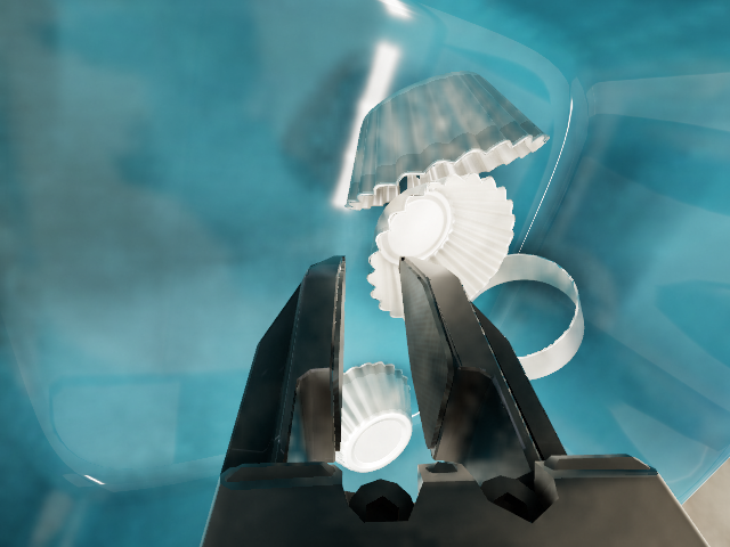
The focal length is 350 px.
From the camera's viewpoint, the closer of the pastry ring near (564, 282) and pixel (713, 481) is the pastry ring near (564, 282).
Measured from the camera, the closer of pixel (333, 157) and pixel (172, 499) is pixel (333, 157).
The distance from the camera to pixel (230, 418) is 14.1 centimeters.
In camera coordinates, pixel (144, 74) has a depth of 7.8 centimeters.
